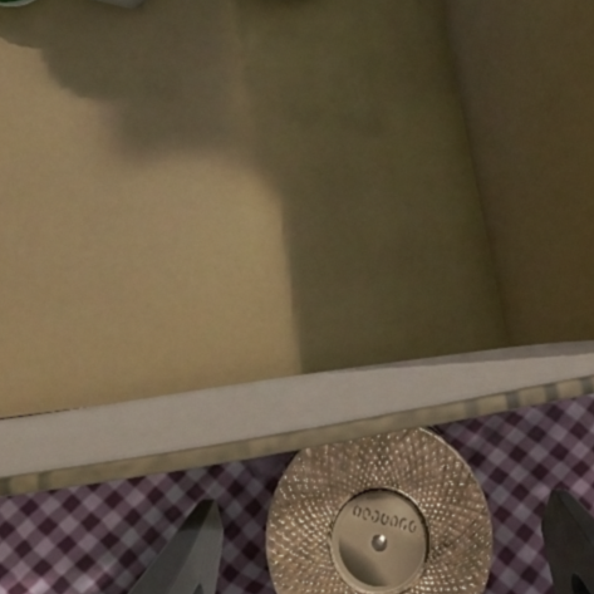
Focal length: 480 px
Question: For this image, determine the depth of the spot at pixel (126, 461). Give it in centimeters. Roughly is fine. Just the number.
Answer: 5

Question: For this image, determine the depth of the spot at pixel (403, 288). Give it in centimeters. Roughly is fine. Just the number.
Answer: 16

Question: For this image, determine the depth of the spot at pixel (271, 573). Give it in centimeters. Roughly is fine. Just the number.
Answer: 12

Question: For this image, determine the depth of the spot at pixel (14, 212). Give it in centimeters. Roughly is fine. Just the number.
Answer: 18

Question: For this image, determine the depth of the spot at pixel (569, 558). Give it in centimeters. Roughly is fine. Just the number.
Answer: 9

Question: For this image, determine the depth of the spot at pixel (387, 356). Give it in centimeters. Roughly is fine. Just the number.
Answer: 16

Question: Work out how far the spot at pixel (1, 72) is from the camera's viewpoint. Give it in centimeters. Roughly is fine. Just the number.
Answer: 19

